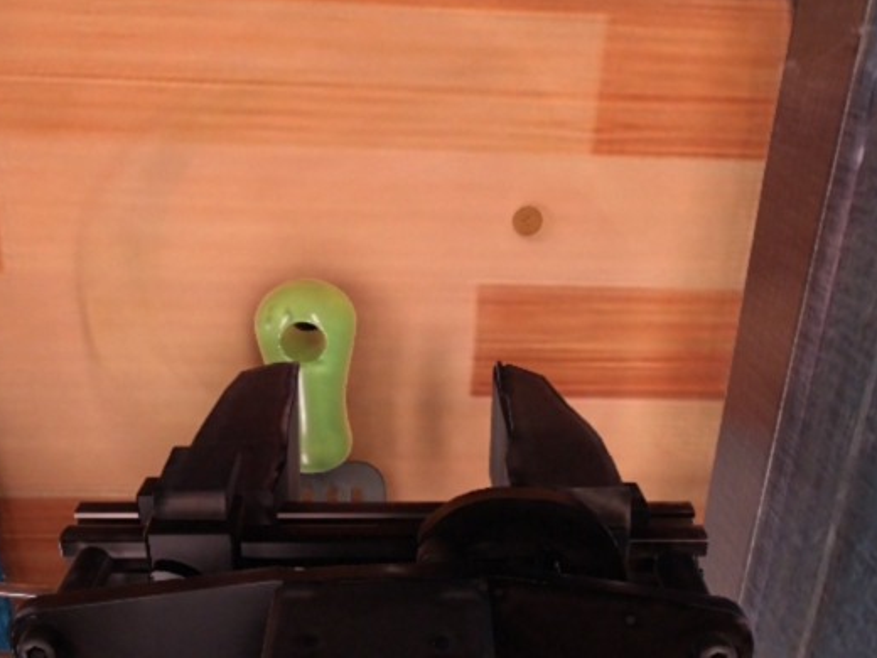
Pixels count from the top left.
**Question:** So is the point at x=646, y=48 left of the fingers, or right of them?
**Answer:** Should be right.

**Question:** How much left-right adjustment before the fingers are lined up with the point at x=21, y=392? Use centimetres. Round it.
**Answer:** Maybe 9 centimetres left.

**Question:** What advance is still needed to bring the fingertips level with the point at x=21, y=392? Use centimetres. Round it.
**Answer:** Approx. 3 centimetres.

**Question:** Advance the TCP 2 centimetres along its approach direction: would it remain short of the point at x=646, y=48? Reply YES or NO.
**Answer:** YES

